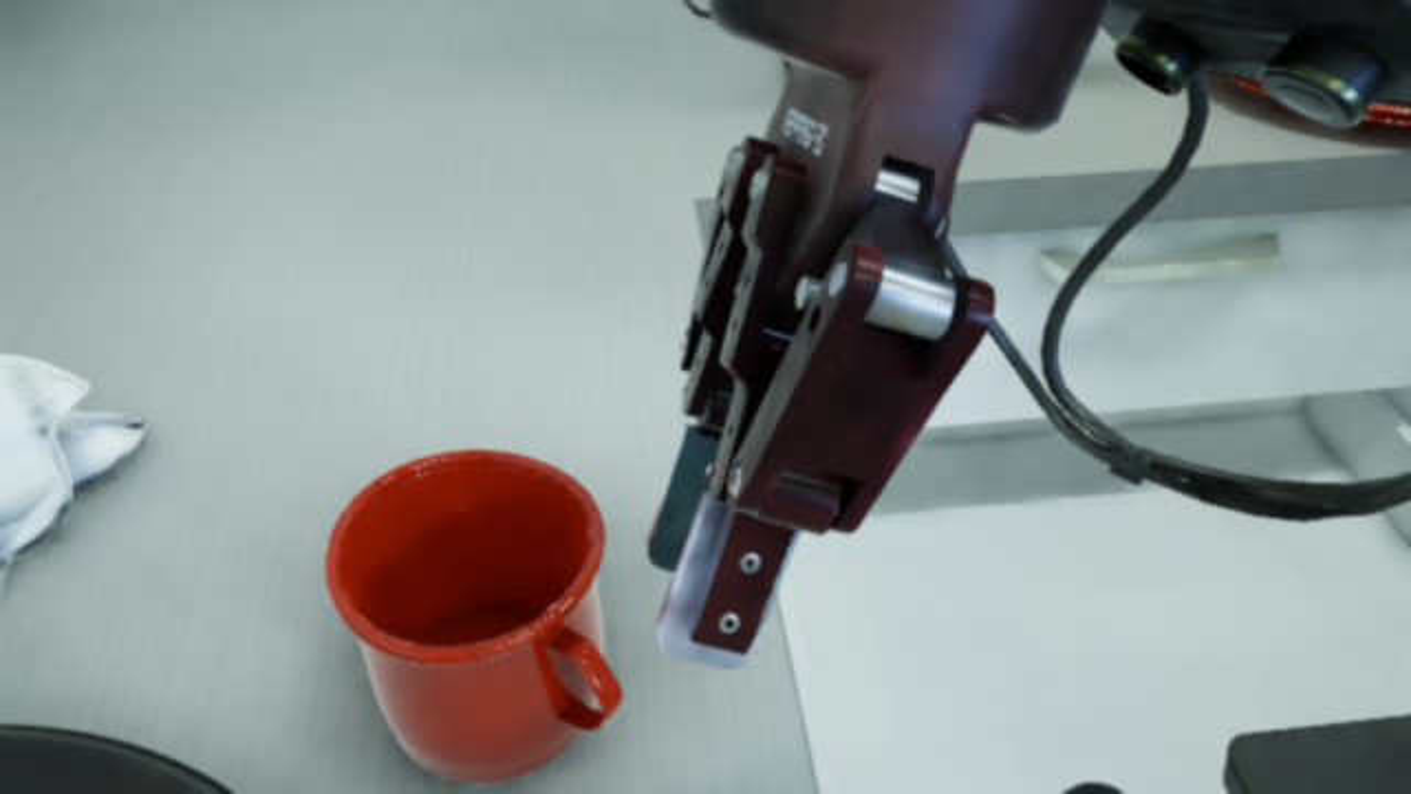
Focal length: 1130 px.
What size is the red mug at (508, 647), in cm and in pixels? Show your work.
Real size: about 11.3 cm
Edges: (421, 458), (558, 756)
Size in pixels = sqrt((558 - 421)^2 + (756 - 458)^2) = 328 px
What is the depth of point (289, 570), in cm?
46.8
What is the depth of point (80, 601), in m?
0.46
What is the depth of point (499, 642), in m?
0.34
